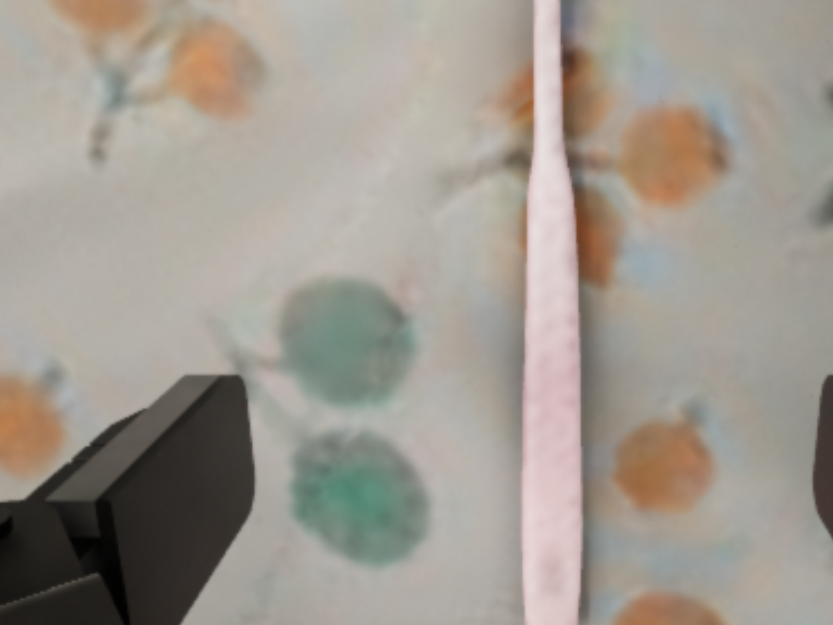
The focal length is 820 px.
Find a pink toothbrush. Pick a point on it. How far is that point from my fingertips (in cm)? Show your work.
Where the fingertips would meet: at (534, 421), depth ≈ 12.4 cm
Pink toothbrush: at (548, 179), depth ≈ 16.6 cm
Forward = object depth - fingertip depth = 16.6 - 12.4 = 4.2 cm
Right of the fingertips ≈ 0.2 cm
Down from the fingertips ≈ -4.2 cm
Distance = √(forward² + right² + down²) = √(4.2² + 0.2² + (-4.2)²) = 5.9 cm
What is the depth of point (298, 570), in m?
0.200
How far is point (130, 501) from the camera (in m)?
0.085
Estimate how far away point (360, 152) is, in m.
0.173
